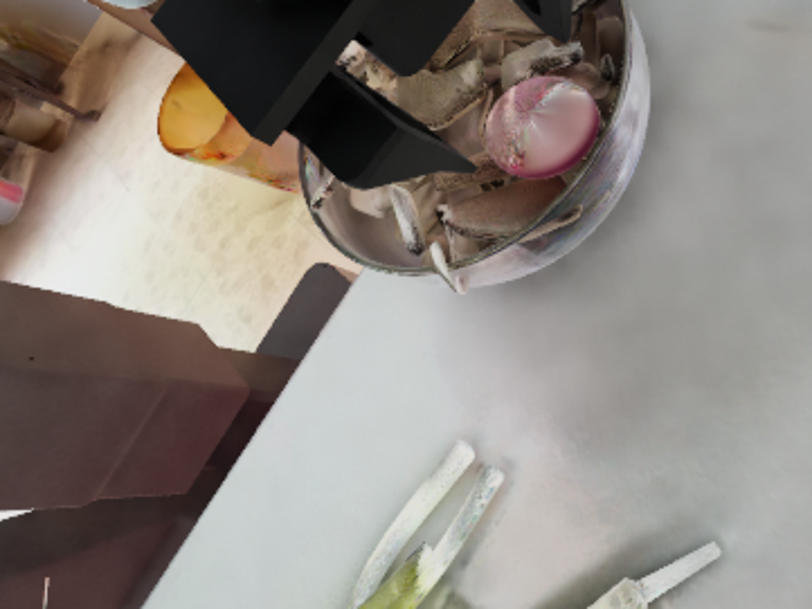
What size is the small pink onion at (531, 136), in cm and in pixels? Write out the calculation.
Real span ~ 4.5 cm
Endpoints: (500, 168), (582, 86)
Span in the image = sqrt((582 - 500)**2 + (168 - 86)**2) = 116 px
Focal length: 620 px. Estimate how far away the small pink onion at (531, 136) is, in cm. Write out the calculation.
Depth = focal length * real span / span in the image = 620 * 4.5 / 116 = 24.1 cm
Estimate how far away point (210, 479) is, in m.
0.890
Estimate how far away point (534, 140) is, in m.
0.234
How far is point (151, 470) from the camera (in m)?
0.709
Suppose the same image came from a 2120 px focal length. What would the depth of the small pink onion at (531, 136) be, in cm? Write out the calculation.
Depth = focal length * real span / span in the image = 2120 * 4.5 / 116 = 82.2 cm
